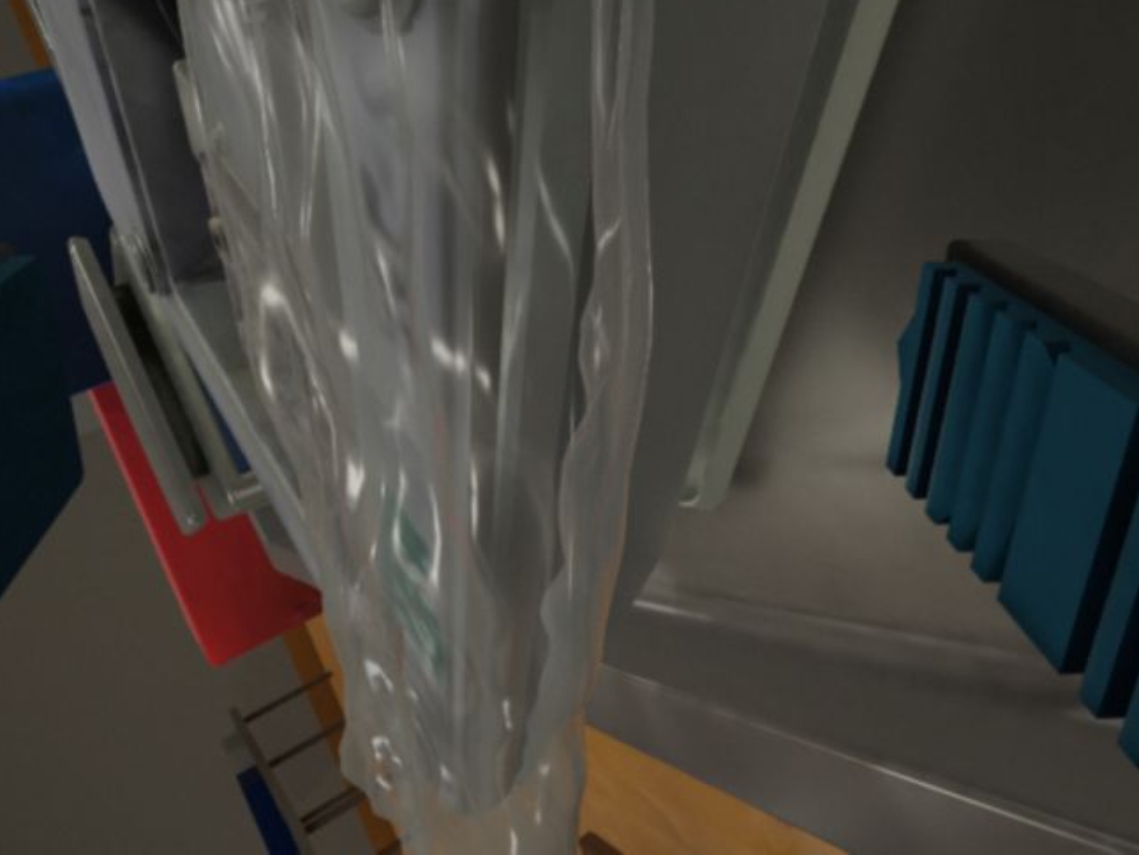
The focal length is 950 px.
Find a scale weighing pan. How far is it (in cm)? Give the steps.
Position in the image: (175, 471)
Edge pixels: (69, 238), (197, 531)
Span in pixels = √((197 − 69)² + (531 − 238)²) = 320 px
True span ≈ 22.3 cm
Distance = focal length × true span ÷ span in pixels = 950 × 22.3 ÷ 320 = 66.2 cm
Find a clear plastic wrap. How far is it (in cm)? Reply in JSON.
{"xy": [492, 365], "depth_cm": 8.3}
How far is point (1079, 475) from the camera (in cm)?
6.1
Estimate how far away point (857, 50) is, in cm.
17.7
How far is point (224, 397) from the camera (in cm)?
30.5
